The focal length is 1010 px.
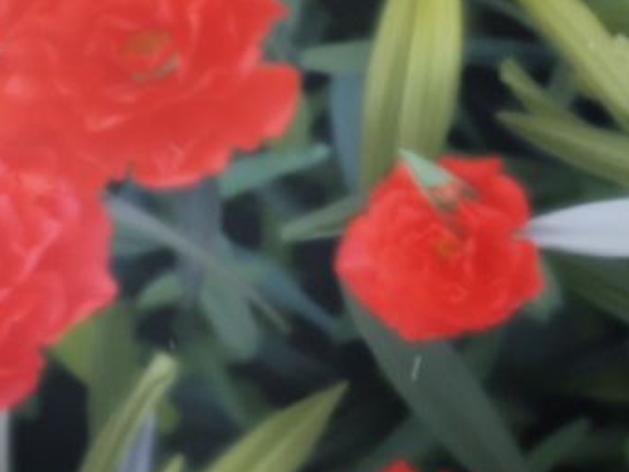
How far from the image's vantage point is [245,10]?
0.083m

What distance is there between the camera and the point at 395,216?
81mm

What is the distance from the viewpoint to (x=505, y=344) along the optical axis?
8.0 cm

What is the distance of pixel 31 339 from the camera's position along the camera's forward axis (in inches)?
3.05

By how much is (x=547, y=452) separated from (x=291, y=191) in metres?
0.028

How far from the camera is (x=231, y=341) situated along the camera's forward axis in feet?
0.257

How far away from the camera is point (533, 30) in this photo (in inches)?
3.30

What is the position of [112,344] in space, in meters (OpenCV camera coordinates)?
(-0.016, 0.008, 0.078)

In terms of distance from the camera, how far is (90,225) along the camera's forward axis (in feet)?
0.260

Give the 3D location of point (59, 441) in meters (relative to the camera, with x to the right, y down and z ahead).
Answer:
(-0.020, 0.016, 0.076)

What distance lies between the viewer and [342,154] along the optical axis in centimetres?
8.1

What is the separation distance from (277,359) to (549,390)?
0.021 metres

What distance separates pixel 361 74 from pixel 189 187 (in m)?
0.017

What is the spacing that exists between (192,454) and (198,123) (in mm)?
26

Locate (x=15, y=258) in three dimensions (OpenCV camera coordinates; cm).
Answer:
(-2.4, 0.2, 7.8)

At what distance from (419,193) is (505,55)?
14 millimetres

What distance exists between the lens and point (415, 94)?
3.24 inches
